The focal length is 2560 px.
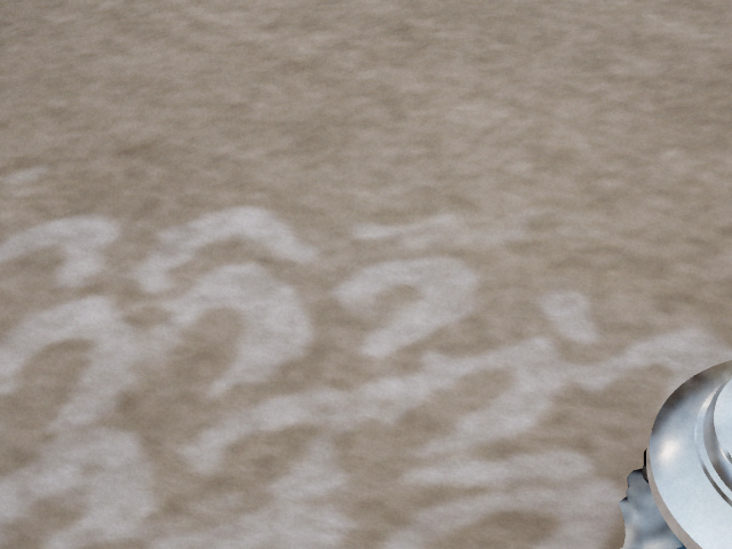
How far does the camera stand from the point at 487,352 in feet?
1.855

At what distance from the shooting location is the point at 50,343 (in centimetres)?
57.4

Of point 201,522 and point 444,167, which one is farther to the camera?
point 444,167

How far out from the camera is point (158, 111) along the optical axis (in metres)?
0.685

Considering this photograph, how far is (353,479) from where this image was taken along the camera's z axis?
1.708 ft

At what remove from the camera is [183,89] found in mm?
697

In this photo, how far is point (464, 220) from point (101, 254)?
88 millimetres

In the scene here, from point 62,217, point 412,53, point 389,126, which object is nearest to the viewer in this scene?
point 62,217

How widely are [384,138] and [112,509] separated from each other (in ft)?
0.598

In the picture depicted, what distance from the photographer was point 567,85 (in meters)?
0.694

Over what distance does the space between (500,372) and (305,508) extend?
67 mm

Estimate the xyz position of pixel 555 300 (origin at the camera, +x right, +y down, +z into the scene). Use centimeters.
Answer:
(4.3, 0.6, 58.6)

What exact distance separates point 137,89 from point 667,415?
0.970 ft

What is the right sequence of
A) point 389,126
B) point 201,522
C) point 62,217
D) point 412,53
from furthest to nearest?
point 412,53 > point 389,126 > point 62,217 > point 201,522

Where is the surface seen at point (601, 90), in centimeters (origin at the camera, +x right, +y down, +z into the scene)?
(6.3, -5.0, 69.0)

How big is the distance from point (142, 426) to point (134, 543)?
4.5 centimetres

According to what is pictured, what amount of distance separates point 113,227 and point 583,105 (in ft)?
0.448

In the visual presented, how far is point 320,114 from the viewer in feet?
2.232

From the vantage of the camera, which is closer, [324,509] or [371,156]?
[324,509]

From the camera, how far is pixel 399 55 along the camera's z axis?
0.715 metres

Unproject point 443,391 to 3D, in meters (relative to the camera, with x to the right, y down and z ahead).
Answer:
(0.017, 0.025, 0.551)

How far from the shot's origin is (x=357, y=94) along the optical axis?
0.692m
